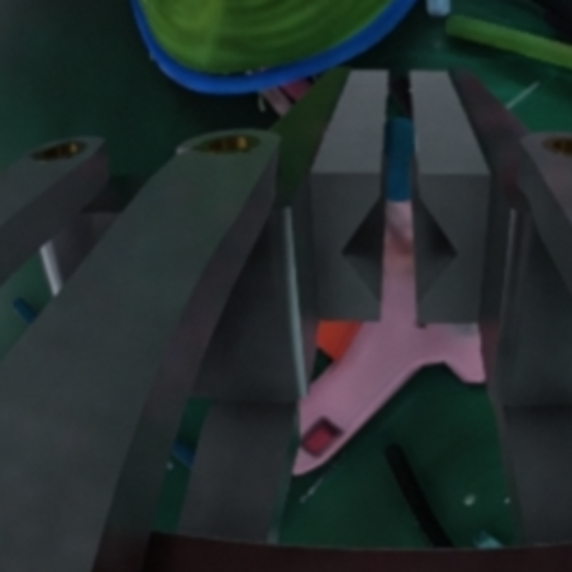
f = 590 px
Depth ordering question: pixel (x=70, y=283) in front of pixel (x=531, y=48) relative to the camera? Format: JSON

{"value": true}

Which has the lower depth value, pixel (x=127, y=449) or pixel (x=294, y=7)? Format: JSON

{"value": "pixel (x=127, y=449)"}

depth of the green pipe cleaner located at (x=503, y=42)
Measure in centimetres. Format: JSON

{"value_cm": 17}

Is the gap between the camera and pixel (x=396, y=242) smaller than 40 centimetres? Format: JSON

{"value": true}

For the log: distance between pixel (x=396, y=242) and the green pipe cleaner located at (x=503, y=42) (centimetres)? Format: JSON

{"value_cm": 8}

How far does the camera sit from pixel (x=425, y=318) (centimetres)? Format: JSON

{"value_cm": 7}

